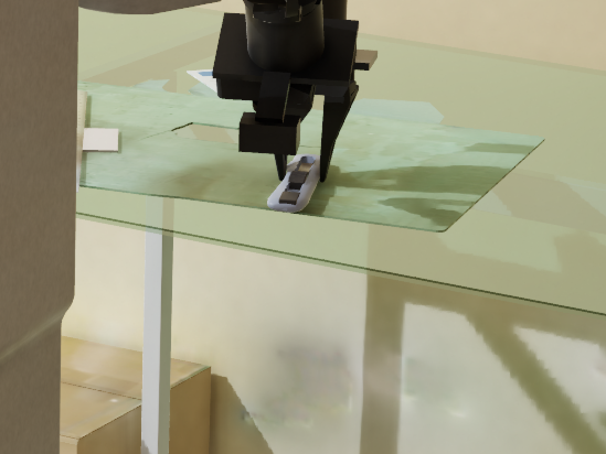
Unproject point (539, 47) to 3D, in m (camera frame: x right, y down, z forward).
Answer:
(0.217, -0.164, 3.007)

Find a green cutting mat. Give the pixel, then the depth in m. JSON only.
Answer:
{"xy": [461, 164], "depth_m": 2.631}

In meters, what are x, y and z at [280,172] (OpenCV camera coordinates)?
(-0.017, -0.043, 2.561)

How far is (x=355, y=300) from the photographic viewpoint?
3.17 metres

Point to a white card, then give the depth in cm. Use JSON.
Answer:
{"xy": [94, 144], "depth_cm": 264.5}

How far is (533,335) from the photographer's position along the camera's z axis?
10.113 ft

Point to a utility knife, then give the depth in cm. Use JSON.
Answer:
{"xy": [287, 201], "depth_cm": 247.9}

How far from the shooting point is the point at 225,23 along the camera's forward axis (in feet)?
8.07

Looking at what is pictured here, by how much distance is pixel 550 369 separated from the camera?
3.08 meters

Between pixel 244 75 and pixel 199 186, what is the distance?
15.3 centimetres

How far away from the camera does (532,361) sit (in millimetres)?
3090

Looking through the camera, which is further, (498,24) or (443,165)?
(498,24)

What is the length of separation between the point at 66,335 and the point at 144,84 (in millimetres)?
549

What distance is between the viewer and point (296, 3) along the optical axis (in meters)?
2.35

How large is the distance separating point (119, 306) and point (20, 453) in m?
1.12

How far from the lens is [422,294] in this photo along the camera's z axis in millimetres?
3130

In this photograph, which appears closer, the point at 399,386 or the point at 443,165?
the point at 443,165

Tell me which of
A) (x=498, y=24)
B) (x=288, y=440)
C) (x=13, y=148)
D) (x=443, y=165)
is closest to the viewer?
(x=13, y=148)

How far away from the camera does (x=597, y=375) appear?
3.06 m

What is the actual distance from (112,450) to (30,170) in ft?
3.36
